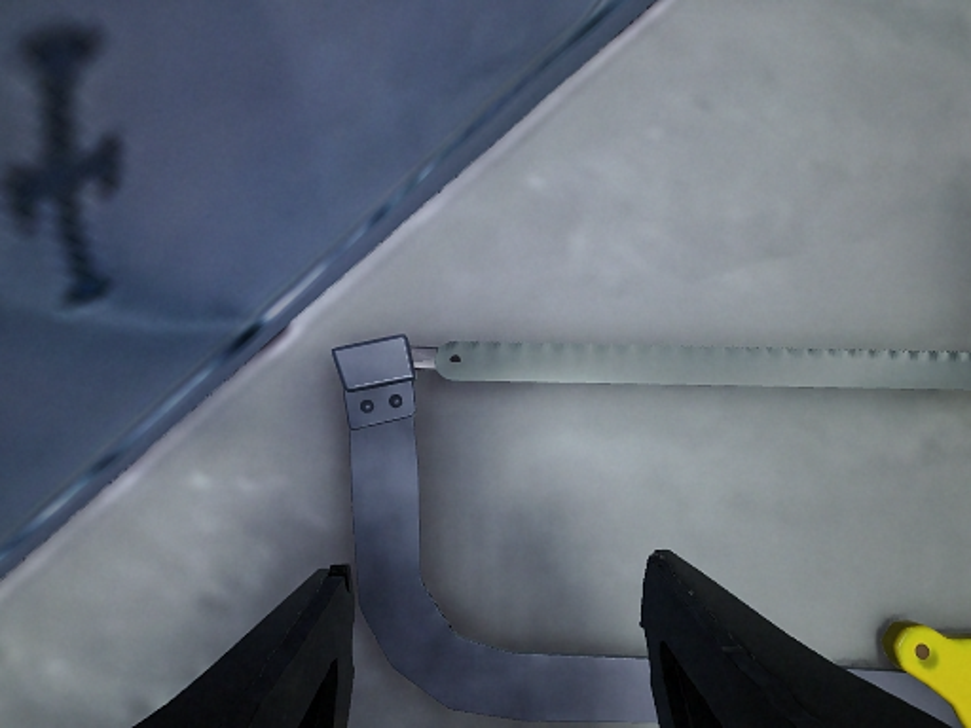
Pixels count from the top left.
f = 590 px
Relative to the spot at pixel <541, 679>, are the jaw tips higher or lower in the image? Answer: higher
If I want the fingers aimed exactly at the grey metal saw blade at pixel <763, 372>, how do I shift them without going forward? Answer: 80 millimeters to the right and 2 millimeters up
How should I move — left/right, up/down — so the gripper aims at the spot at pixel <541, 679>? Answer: 14 millimeters to the right and 70 millimeters down
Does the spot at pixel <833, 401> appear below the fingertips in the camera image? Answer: no
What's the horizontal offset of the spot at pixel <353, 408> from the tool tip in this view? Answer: 38 millimeters to the left
